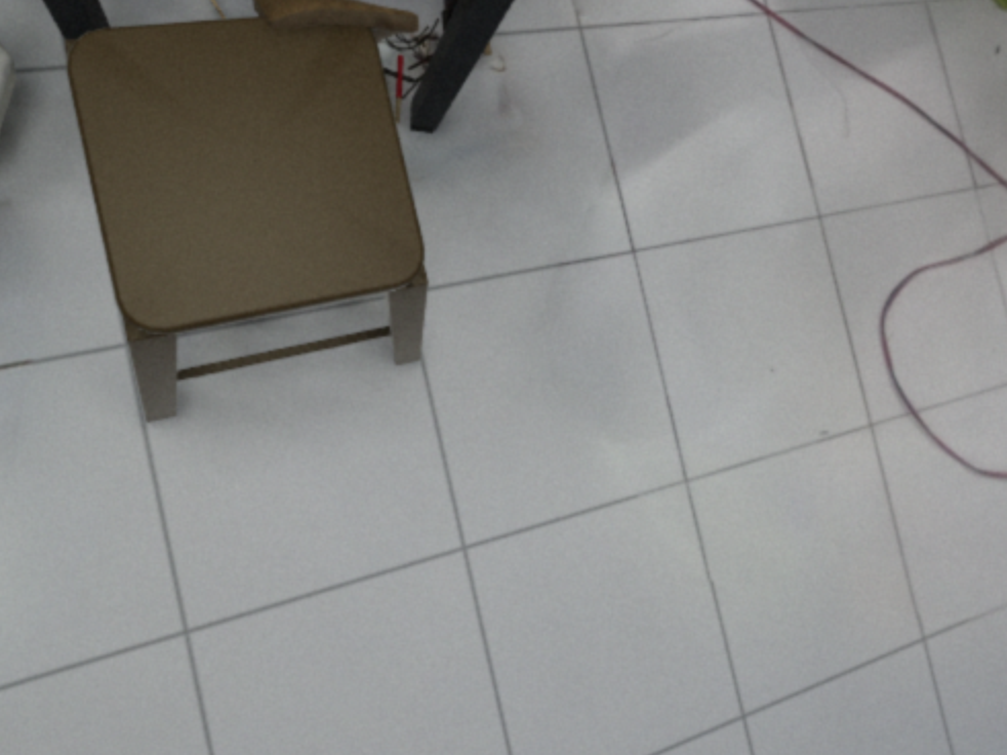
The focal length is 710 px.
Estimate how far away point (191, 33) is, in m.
0.624
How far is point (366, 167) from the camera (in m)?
0.655
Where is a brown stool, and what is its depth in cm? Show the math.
Location: (171, 132)
Endpoints: (100, 227), (404, 162)
Size in the image = sqrt((404 - 100)^2 + (227 - 162)^2) = 311 px
Real size: about 26.6 cm
Distance = focal length * real size / size in the image = 710 * 26.6 / 311 = 60.7 cm
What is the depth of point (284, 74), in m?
0.643
